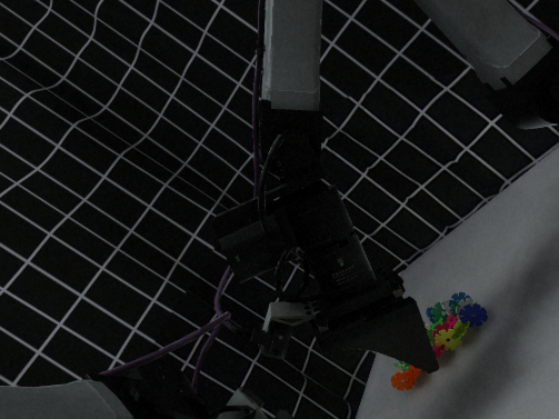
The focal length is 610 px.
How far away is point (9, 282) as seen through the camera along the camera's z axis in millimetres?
787

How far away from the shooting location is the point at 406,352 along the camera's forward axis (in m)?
0.590

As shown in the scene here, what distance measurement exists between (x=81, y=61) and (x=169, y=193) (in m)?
0.285

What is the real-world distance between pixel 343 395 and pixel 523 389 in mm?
389

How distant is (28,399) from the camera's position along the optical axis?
374mm

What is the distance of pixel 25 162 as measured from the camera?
0.914 metres

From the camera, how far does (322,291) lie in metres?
0.604

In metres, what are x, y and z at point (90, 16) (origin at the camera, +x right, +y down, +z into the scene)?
(-0.310, -0.317, 1.005)

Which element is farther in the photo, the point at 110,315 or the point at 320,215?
the point at 110,315

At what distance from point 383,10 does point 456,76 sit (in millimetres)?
138

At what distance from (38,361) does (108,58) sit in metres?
0.541

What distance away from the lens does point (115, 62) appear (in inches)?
41.14

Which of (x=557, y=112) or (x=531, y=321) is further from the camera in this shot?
(x=531, y=321)

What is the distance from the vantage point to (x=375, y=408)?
85.1 cm

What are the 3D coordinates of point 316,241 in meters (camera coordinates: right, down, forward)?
(0.035, 0.031, 0.585)

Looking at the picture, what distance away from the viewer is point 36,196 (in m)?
0.872

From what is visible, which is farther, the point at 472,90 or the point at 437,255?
the point at 437,255

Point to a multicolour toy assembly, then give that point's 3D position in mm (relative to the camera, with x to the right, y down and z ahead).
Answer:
(465,313), at (219, 124, 721)
